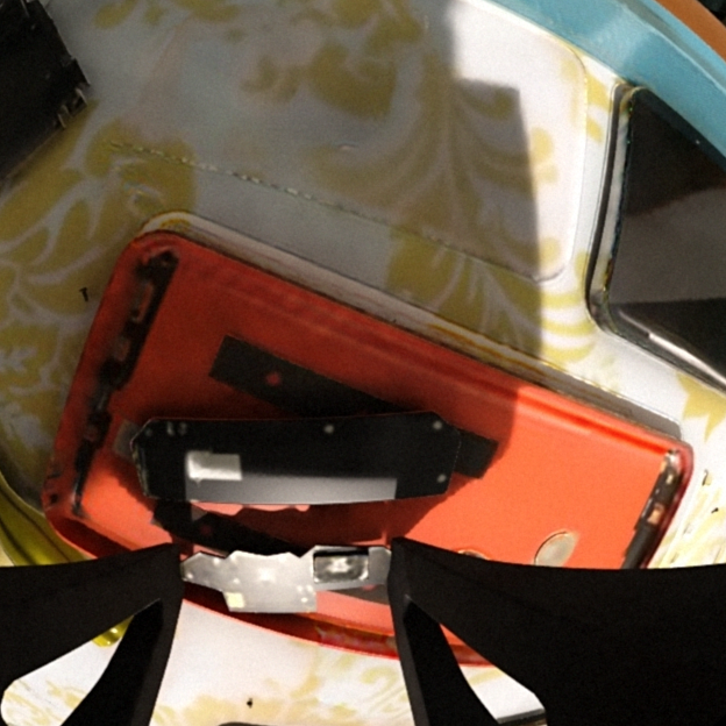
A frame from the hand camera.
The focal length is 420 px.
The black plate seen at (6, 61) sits 6.2 cm from the camera.
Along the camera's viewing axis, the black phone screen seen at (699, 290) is 9.4 cm out.
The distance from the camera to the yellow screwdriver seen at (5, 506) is 7.1 cm.
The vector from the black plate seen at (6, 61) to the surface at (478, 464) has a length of 16.6 cm.
